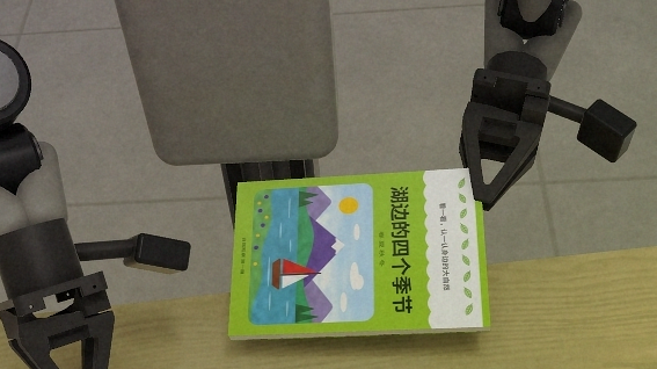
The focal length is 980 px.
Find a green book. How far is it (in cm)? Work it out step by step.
Pixel: (377, 251)
Edge pixels: (233, 258), (485, 249)
Size in the image = sqrt((485 - 233)^2 + (258 - 249)^2) = 252 px
Physical size ≈ 21.3 cm
Distance from the camera = focal length * physical size / size in the image = 980 * 21.3 / 252 = 82.8 cm
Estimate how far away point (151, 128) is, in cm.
86.2
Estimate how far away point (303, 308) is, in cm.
81.0
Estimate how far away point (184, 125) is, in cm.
84.9
